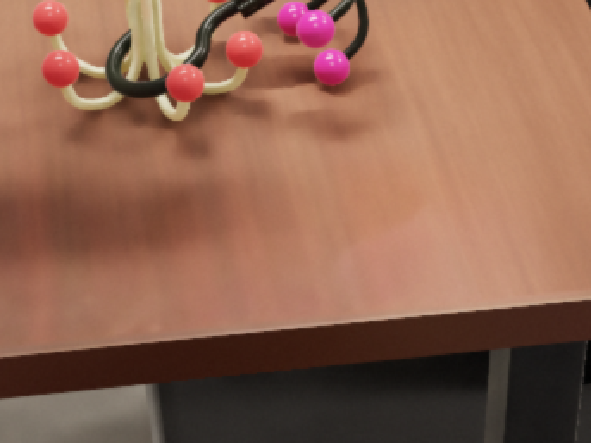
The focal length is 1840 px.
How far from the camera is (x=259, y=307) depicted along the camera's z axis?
848 millimetres

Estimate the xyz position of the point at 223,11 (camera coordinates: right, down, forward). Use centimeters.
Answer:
(-3.8, -11.1, 97.4)

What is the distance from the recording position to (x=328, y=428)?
1.458 m

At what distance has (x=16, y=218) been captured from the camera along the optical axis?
2.965ft

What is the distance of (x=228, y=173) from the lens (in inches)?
36.66

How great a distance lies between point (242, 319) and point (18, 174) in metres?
0.163

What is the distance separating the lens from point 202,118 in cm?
97.1

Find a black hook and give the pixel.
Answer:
(331,73)

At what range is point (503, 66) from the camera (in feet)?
3.302

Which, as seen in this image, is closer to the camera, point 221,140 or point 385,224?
point 385,224

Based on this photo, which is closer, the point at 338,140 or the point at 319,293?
the point at 319,293

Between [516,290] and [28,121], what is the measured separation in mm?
282

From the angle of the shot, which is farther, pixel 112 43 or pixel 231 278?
pixel 112 43

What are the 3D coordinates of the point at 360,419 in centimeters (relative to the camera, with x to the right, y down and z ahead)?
(5.2, 15.7, 146.6)

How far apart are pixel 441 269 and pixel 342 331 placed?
61 millimetres

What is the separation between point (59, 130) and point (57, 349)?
0.173 meters

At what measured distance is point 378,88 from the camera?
3.250ft

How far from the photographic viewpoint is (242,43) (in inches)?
37.56
